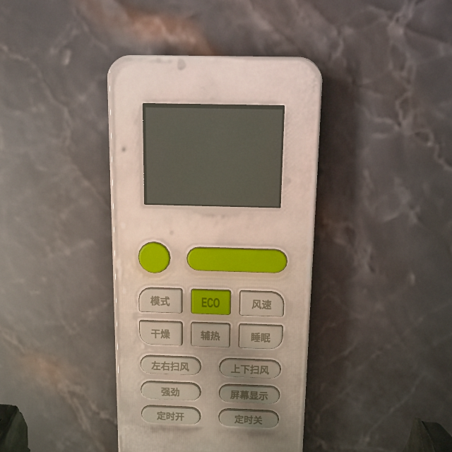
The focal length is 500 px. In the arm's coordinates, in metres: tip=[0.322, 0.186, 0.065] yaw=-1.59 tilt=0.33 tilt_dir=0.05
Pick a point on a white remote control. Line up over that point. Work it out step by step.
White remote control: at (235, 173)
Where the gripper would land: (226, 347)
Gap right in the picture ≈ 0.000 m
Gap up in the picture ≈ 0.049 m
Picture right, in the arm's axes = (cos(yaw), sin(yaw)) = (cos(-1.59), sin(-1.59)) = (-0.019, -1.000)
Picture up, in the arm's axes = (-sin(yaw), cos(yaw)) = (1.000, -0.019)
Move = gap right × picture right + gap up × picture up = 0.000 × (-0.019, -1.000) + 0.049 × (1.000, -0.019) = (0.049, -0.001) m
Goal = tip + move = (0.322, 0.186) + (0.049, -0.001) = (0.371, 0.185) m
Distance to move = √(0.049² + (-0.001)²) = 0.049 m
Lined up before the move (within 0.02 m)? 0.049 ≥ 0.02, so no
